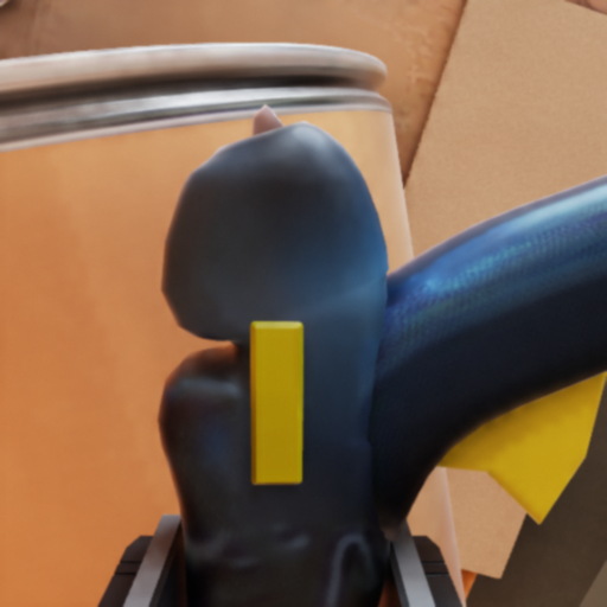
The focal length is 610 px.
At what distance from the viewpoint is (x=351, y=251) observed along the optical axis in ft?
0.38

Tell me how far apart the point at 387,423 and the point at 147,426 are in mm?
118

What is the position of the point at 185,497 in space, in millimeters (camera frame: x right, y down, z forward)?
(-24, 40, 125)

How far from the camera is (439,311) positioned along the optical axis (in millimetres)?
119

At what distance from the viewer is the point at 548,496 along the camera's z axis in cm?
13.7

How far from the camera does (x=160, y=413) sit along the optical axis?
0.12 meters

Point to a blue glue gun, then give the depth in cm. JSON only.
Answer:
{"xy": [489, 338], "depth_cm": 12.0}

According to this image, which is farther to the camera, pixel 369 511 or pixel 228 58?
pixel 228 58

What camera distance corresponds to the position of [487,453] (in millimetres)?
134

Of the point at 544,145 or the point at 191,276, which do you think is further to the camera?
the point at 544,145

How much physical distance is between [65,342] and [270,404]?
11.3 cm

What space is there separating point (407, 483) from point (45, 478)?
0.452 ft

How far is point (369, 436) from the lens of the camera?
0.401ft

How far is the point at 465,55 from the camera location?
0.55 m

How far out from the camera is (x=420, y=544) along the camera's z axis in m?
0.15

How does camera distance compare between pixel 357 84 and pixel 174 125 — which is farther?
pixel 357 84

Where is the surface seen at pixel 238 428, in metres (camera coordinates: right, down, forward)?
(-0.013, 0.024, 0.118)

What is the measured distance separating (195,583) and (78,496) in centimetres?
9.7
